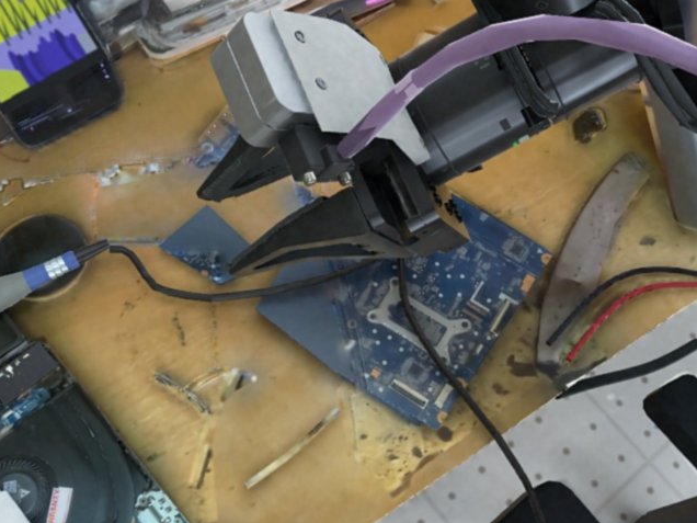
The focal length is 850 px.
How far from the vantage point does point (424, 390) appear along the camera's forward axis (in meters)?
0.524

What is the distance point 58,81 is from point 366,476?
32.8 centimetres

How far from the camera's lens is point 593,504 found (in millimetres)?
1276

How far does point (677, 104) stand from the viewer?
30.4 cm

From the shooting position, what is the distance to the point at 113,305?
1.750 ft

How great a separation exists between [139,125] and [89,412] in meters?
0.207

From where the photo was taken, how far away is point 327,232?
13.57 inches

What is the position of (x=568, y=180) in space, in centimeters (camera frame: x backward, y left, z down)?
(-60.6, -15.7, -5.8)

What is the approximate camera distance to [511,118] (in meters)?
0.338

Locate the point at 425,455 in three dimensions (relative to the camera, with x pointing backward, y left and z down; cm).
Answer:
(-51.7, -4.7, 11.8)

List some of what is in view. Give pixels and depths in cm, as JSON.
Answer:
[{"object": "small blue-grey slab", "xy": [203, 240], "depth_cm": 55.3}, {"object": "black cord", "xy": [402, 292], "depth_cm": 54.3}, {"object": "curved grey-brown strip", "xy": [584, 234], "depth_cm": 58.6}]

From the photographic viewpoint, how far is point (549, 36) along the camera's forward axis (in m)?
0.217

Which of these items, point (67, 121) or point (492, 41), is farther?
point (67, 121)

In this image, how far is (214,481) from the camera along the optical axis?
0.497 meters

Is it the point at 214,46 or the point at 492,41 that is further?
the point at 214,46

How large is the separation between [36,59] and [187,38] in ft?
0.339

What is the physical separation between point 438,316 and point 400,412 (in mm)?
66

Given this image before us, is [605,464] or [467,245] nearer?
[467,245]
